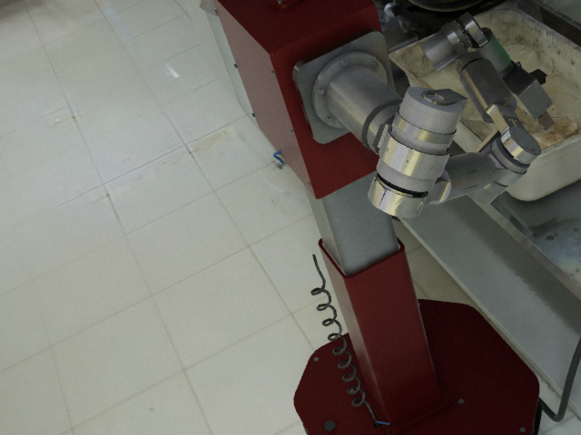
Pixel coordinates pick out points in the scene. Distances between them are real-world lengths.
Determine the distance from the spot at x=103, y=414 to the spot at x=257, y=57. No need to be exact.
=> 172 centimeters.
Determine the distance from the spot at x=201, y=192 to the spot at x=553, y=333. No need to be exact.
=> 161 centimeters.
Determine the distance from the spot at x=268, y=186 to the spot at x=567, y=183. No need to be exact.
=> 173 centimeters.
Ranking the spot at x=193, y=384 and the spot at x=257, y=57 by distance from the camera, which comes out farther?
=> The spot at x=193, y=384.
From the camera, how far is the spot at x=103, y=414? No need to be exact.
=> 259 centimeters.
